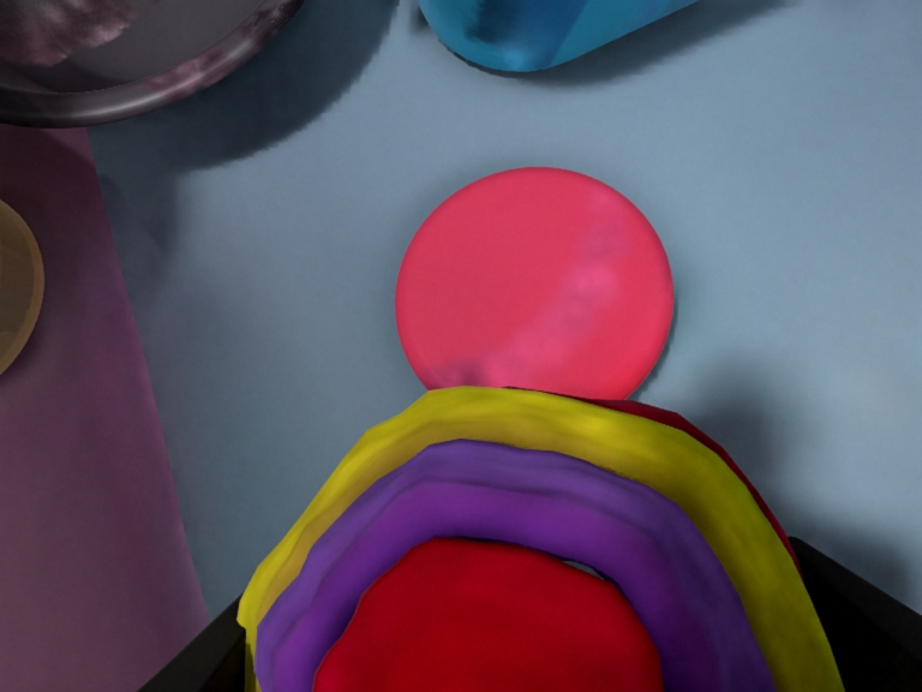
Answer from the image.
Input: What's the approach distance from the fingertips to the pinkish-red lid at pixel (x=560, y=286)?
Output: Approximately 3.5 in.
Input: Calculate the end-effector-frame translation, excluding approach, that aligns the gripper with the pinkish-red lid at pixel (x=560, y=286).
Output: I'd say 0.5 in to the right and 0.4 in up.
